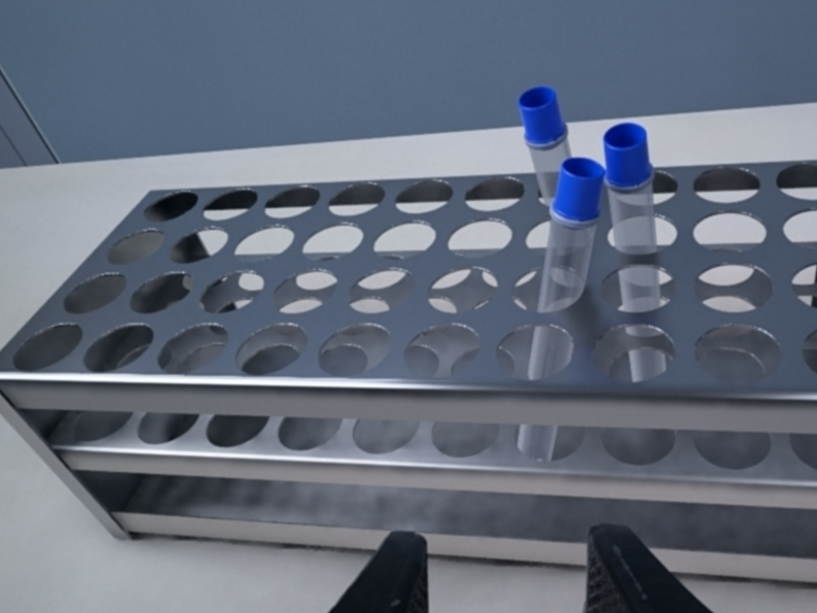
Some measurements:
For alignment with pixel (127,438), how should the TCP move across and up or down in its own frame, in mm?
123 mm left; 31 mm down
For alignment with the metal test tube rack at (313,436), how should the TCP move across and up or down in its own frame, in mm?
73 mm left; 53 mm down
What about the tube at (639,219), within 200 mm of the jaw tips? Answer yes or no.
Yes
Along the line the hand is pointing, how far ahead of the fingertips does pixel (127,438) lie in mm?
130 mm
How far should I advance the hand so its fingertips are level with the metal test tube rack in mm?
178 mm
